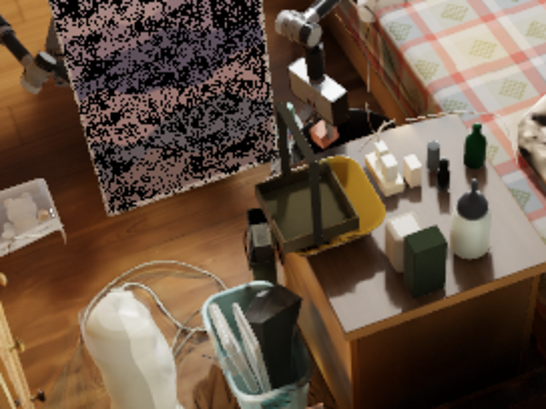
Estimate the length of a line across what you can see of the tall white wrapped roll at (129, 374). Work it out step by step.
Physical size ≈ 16.0 cm
Opposite edges: (104, 383), (173, 360)
Size in the image = √((173 - 104)² + (383 - 360)²) = 73 px
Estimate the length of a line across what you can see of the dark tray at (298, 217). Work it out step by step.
Physical size ≈ 17.1 cm
Opposite edges: (256, 198), (326, 161)
Size in the image = √((326 - 256)² + (198 - 161)²) = 79 px
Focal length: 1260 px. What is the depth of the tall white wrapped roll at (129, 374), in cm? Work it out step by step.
Distance from the camera = focal length · physical size / size in the image = 1260 · 16.0 / 73 = 276.2 cm
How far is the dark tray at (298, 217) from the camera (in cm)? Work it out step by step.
Distance from the camera = focal length · physical size / size in the image = 1260 · 17.1 / 79 = 272.7 cm
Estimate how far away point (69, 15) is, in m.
1.614
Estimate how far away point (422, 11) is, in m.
3.097
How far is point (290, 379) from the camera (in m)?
2.917
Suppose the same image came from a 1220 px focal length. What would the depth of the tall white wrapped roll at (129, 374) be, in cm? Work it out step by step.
Distance from the camera = focal length · physical size / size in the image = 1220 · 16.0 / 73 = 267.4 cm
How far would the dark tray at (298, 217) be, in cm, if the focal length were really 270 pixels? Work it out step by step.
Distance from the camera = focal length · physical size / size in the image = 270 · 17.1 / 79 = 58.4 cm
